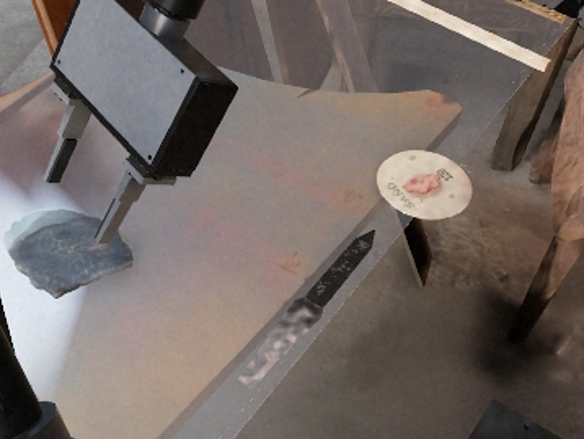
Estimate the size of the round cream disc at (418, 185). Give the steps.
Actual span: about 9.3 cm
Edges: (376, 185), (471, 185)
Span in the image = 471 - 376 = 95 px
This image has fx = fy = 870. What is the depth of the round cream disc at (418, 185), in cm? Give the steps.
Depth = focal length * actual span / span in the image = 870 * 9.3 / 95 = 85.2 cm
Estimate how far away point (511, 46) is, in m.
0.974
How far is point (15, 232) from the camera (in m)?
0.774
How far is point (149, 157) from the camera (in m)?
0.650
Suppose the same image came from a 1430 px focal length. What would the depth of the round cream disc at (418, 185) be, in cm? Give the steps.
Depth = focal length * actual span / span in the image = 1430 * 9.3 / 95 = 140.0 cm
